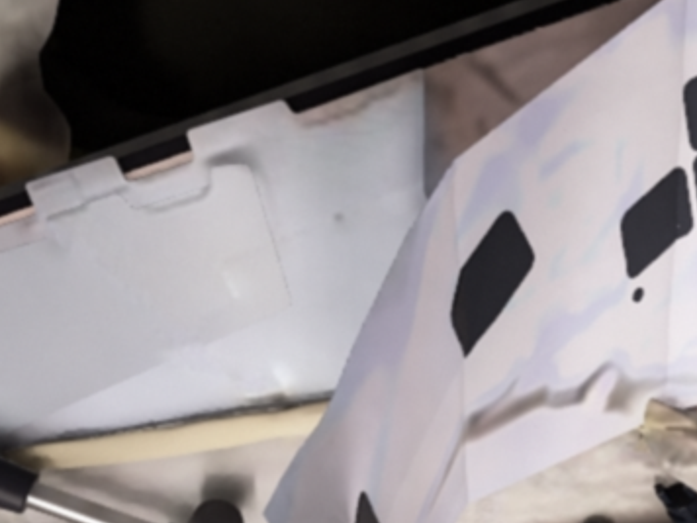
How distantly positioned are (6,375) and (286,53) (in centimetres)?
34.8

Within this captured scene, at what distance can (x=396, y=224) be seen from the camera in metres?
0.247

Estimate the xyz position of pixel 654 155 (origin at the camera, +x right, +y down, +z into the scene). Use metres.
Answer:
(0.102, -0.035, 0.230)

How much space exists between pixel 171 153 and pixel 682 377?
0.223 m

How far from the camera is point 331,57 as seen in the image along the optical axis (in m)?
0.529

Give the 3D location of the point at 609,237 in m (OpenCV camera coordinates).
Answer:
(0.086, -0.007, 0.225)

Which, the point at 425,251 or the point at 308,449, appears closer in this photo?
the point at 308,449

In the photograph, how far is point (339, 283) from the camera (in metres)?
0.256

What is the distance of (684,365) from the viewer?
274 millimetres

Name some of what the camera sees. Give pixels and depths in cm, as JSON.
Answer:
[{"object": "white sheet", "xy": [678, 189], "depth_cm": 24.5}]

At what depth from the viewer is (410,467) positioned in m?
0.150

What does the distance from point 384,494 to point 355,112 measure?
141 millimetres

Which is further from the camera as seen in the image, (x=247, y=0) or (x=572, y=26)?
(x=247, y=0)

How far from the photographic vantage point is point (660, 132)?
22.8cm

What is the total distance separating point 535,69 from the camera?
0.230 m

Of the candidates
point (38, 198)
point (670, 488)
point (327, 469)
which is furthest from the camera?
point (670, 488)

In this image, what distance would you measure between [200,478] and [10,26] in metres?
0.259

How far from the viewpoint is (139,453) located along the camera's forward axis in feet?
0.908
